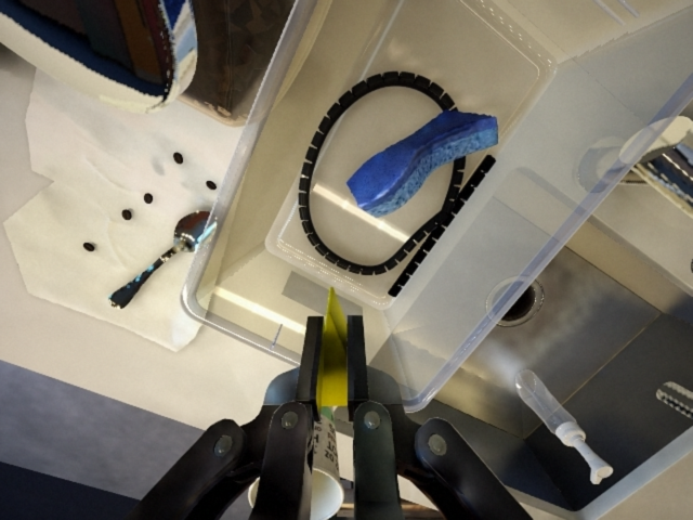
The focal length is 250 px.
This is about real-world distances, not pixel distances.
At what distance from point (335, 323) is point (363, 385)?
0.091 ft

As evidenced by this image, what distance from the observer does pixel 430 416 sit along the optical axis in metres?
0.509

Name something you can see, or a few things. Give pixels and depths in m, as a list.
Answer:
- clear soap pump bottle (534, 399): 0.509 m
- metal spoon (190, 230): 0.257 m
- black slotted strip (426, 246): 0.261 m
- blue sponge (375, 189): 0.191 m

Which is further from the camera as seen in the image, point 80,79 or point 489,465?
point 489,465

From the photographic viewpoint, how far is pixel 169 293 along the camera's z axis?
28.2 cm

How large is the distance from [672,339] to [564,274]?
0.800ft

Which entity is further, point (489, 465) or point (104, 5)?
point (489, 465)

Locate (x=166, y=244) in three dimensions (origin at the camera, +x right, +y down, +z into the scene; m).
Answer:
(-0.191, -0.017, 0.264)

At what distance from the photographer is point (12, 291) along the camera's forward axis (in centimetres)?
27.7

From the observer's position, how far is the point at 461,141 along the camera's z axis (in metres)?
0.180

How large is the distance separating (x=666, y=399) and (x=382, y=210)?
21.9 centimetres

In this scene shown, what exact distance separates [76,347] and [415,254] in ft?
1.370

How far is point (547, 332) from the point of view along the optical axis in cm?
52.6

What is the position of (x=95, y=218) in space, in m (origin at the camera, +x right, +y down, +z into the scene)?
(-0.253, -0.042, 0.253)

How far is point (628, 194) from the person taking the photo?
26.6 centimetres

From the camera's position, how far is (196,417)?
0.346 metres

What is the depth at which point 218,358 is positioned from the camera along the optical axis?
0.315 meters

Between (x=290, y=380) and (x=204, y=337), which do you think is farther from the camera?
(x=204, y=337)
